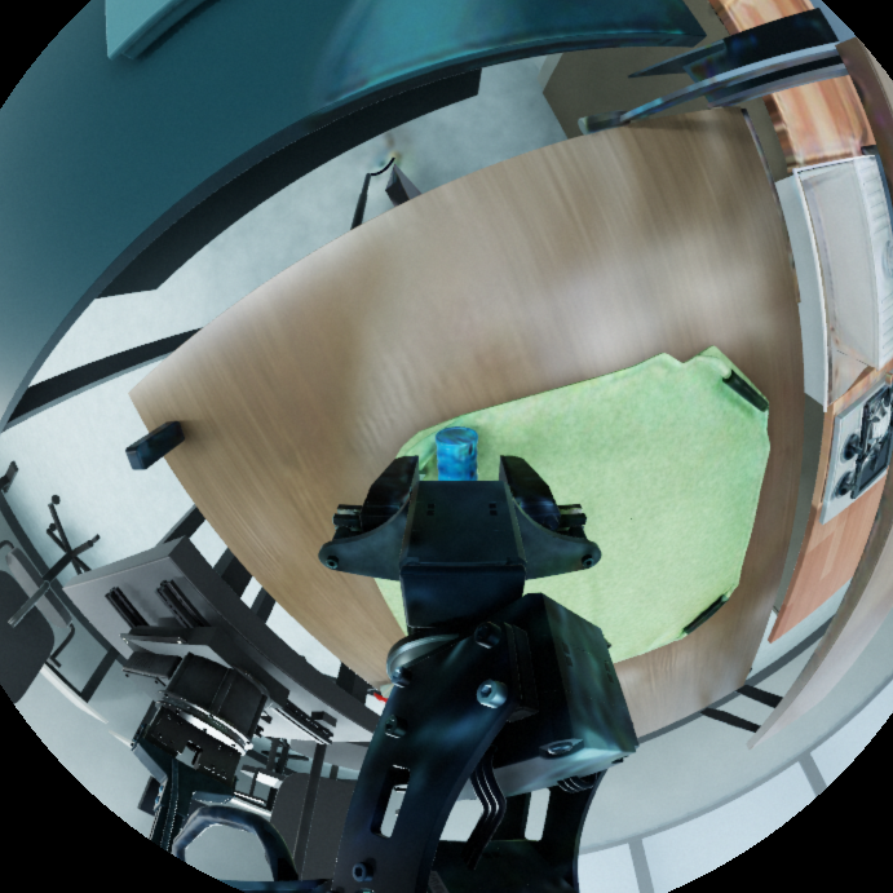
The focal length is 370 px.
In a straight line, how far is the spot at pixel (405, 288) from the fingertips? Tell me briefly.
95 mm away.

State whether the spot at pixel (536, 352) appears left or right of the gripper. Tell me briefly.
Right, judging by the image.

For the TCP to reach the spot at pixel (661, 427), what translation is needed in the TCP frame? Tell me briefly.
Roughly 124 mm to the right, 10 mm up and 26 mm forward.

